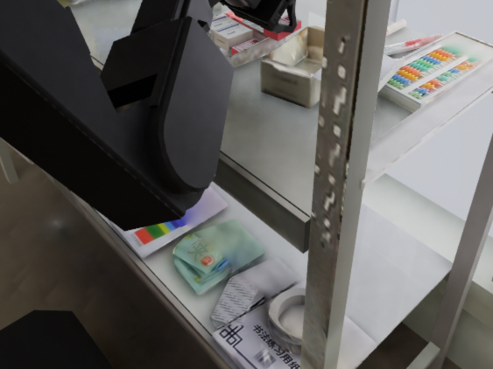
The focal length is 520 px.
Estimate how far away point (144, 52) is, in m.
0.477
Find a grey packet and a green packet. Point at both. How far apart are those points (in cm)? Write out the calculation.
Grey packet: at (272, 277), depth ≈ 107.8 cm
Green packet: at (199, 257), depth ≈ 110.8 cm
Gap in the image plane ≈ 16.0 cm
Depth gap = 110.8 − 107.8 = 3.0 cm
Distance = √(gap in the image plane² + depth gap²) = √(16.0² + 3.0²) = 16.3 cm
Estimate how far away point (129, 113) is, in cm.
40.4
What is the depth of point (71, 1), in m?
1.016
